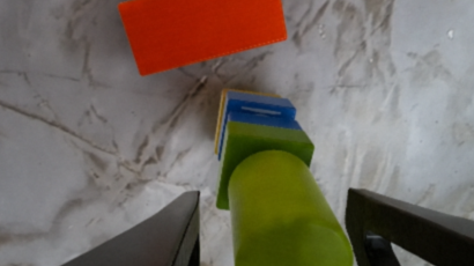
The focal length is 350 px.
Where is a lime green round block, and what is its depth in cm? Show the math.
Pixel: (303, 231)
Endpoints: (233, 256), (330, 207)
Size in the image = √((330 − 233)² + (256 − 207)²) = 109 px
Actual size ≈ 2.7 cm
Distance = focal length × actual size ÷ size in the image = 350 × 2.7 ÷ 109 = 8.7 cm
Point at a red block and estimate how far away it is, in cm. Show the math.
Pixel: (214, 31)
Endpoints: (129, 41), (280, 0)
Size in the image = √((280 − 129)² + (41 − 0)²) = 156 px
Actual size ≈ 5.7 cm
Distance = focal length × actual size ÷ size in the image = 350 × 5.7 ÷ 156 = 12.8 cm
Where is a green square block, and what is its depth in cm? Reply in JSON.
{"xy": [293, 140], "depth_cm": 11.5}
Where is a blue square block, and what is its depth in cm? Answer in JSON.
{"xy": [263, 103], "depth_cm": 14.0}
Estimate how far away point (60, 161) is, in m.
0.181
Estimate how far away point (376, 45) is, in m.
0.162
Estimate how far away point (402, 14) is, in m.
0.157
